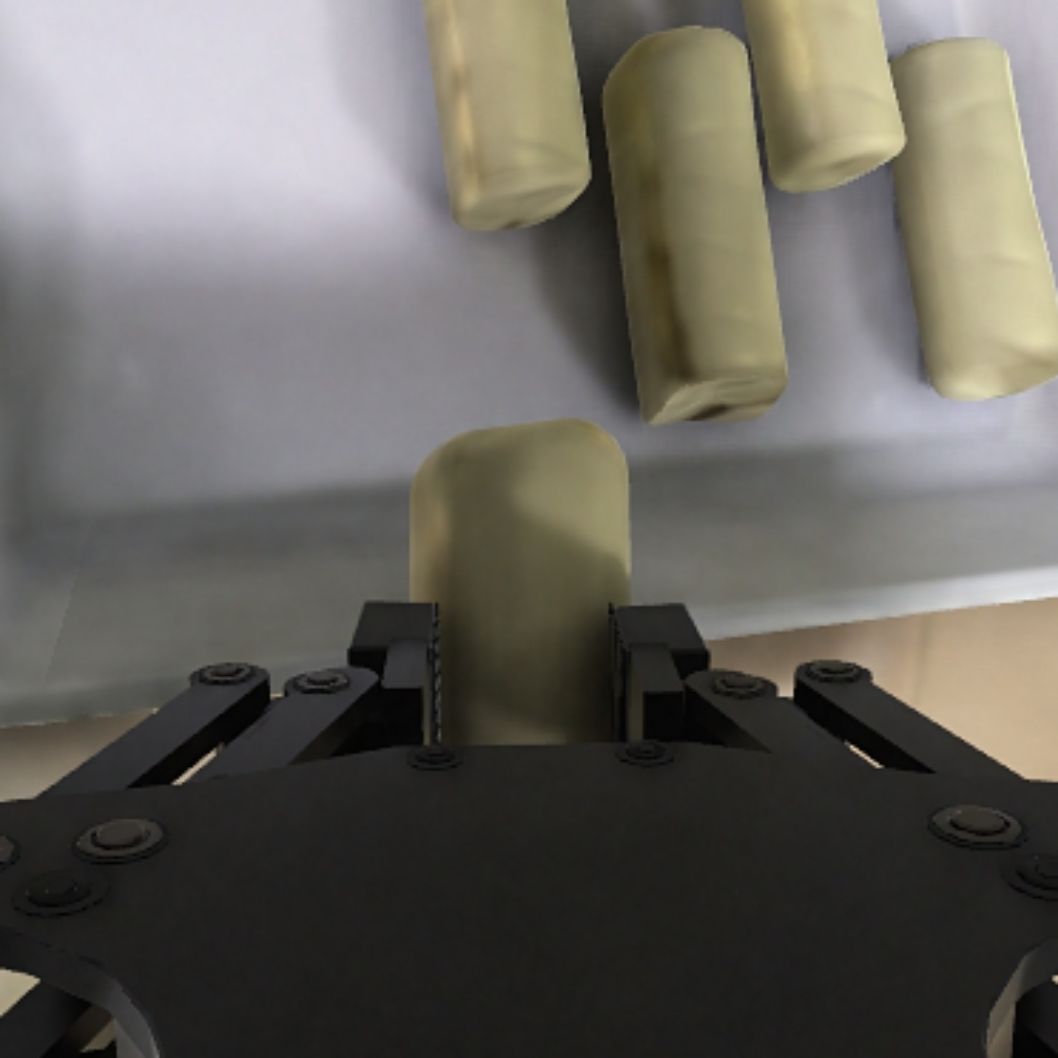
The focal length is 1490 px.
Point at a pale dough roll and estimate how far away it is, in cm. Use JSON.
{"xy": [996, 325], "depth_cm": 26.6}
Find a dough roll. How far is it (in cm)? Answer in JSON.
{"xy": [829, 123], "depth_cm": 25.7}
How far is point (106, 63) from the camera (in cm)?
24.7
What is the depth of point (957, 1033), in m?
0.080
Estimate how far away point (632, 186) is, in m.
0.256
